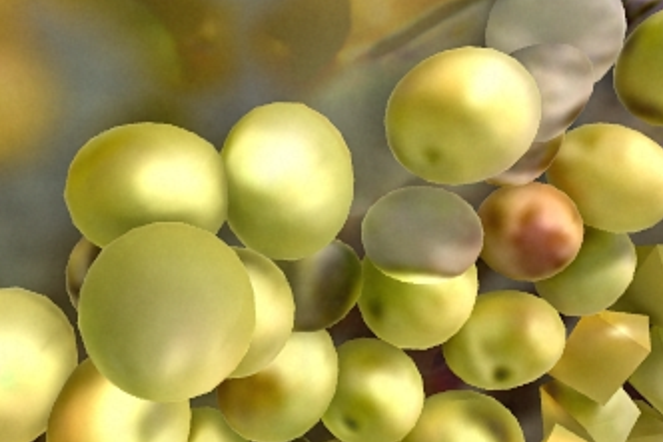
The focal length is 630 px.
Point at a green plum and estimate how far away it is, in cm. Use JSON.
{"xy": [180, 309], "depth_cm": 12.7}
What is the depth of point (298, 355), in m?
0.183
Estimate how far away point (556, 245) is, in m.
0.200
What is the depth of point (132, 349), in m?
0.128
